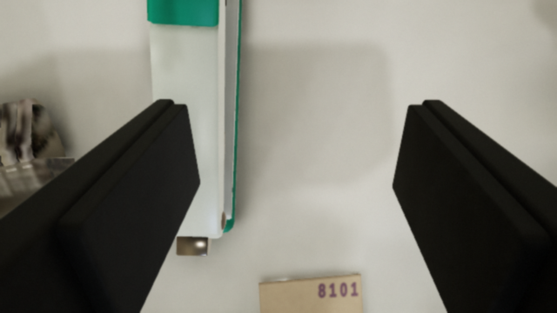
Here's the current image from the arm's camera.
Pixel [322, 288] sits 137 millimeters from the camera.
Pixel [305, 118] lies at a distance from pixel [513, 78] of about 100 millimeters.
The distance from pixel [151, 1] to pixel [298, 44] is 68 millimeters.
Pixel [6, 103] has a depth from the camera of 115 millimeters.
